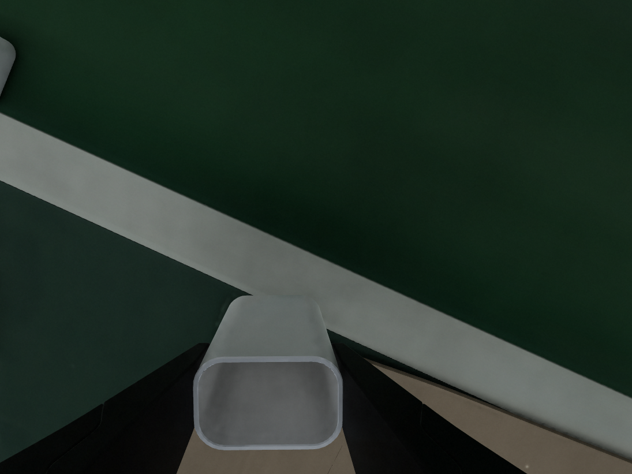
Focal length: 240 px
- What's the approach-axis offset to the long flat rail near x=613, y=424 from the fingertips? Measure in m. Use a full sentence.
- The gripper's remaining advance to be level with the long flat rail is 0.06 m.
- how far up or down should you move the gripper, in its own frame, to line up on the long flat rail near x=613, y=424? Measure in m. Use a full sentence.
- The up/down offset of the long flat rail near x=613, y=424 from the tool axis, in gripper coordinates, is 0.08 m down.
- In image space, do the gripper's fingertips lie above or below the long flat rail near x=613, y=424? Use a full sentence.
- The gripper's fingertips appear above the long flat rail near x=613, y=424 in the 2D image.
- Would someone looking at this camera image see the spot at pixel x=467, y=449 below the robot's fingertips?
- Yes.
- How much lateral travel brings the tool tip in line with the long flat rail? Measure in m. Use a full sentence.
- The left/right gap between the gripper fingers and the long flat rail measures 0.21 m to the right.
